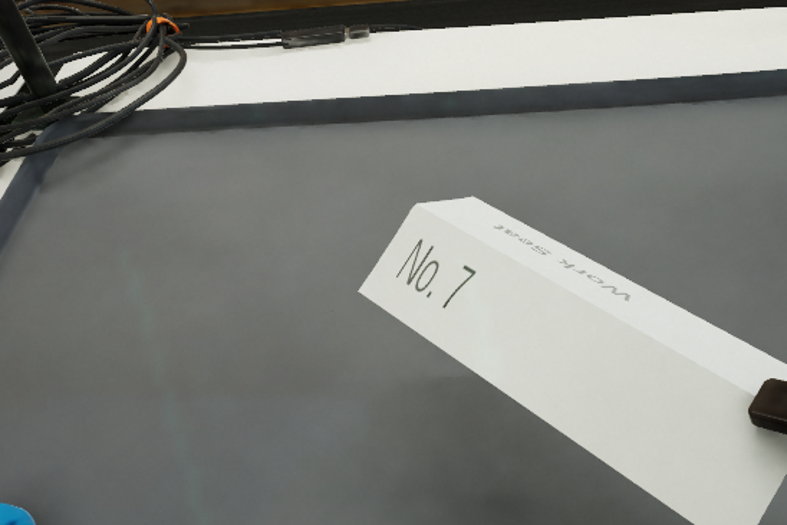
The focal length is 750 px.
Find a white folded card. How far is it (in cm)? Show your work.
Pixel: (671, 383)
Edges: (402, 223), (786, 473)
Size in the image = sqrt((786 - 402)^2 + (473 - 223)^2) = 458 px
Actual size: about 20.9 cm
Depth = focal length * actual size / size in the image = 750 * 20.9 / 458 = 34.2 cm
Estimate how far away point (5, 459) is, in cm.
45.7
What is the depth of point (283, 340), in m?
0.50
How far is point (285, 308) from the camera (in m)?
0.52
